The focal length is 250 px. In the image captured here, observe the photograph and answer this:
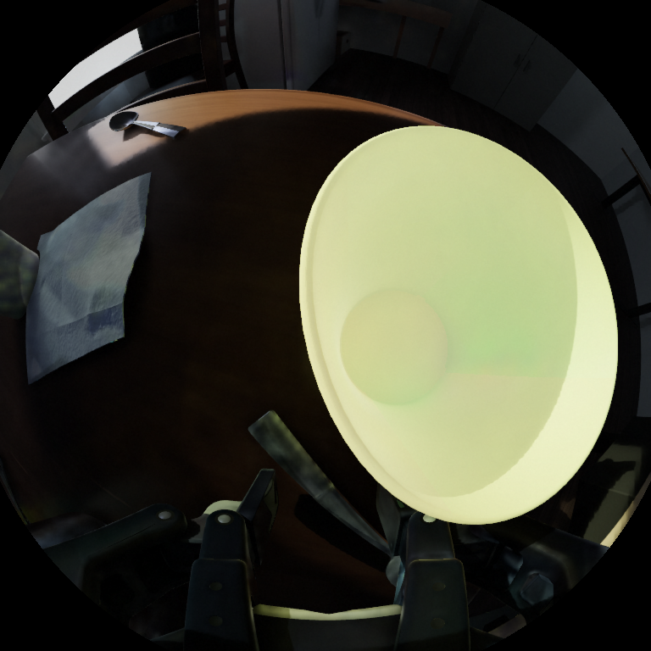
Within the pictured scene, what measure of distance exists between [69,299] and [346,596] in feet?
0.87

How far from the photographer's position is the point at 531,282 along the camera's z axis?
0.205 feet

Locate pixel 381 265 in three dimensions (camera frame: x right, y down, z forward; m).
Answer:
(0.021, -0.023, 0.092)

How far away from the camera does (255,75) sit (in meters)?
0.87

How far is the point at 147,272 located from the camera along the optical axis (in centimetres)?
11.8

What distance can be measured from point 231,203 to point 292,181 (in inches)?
1.50

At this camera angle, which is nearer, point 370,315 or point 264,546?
point 264,546

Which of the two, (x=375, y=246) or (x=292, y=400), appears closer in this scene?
(x=375, y=246)

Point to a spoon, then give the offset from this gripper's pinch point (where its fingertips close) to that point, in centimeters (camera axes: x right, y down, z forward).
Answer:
[281,443], offset (-2.0, -2.1, 0.2)

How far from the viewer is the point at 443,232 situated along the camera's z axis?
0.246 ft

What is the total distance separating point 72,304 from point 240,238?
131mm

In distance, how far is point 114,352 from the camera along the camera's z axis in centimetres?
10.8

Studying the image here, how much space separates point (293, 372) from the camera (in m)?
0.11

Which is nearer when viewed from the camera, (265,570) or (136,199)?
(265,570)

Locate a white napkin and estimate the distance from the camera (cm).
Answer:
[75,310], 10.5 cm

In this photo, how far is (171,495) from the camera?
0.10 metres

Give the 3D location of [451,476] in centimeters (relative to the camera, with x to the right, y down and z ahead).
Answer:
(2.6, 3.1, 4.0)

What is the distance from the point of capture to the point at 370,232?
65 millimetres

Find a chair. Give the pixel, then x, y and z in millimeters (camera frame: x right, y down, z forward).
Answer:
[235, 67], at (-456, -1303, 703)

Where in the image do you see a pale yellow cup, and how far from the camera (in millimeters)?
(447,222), 70 millimeters
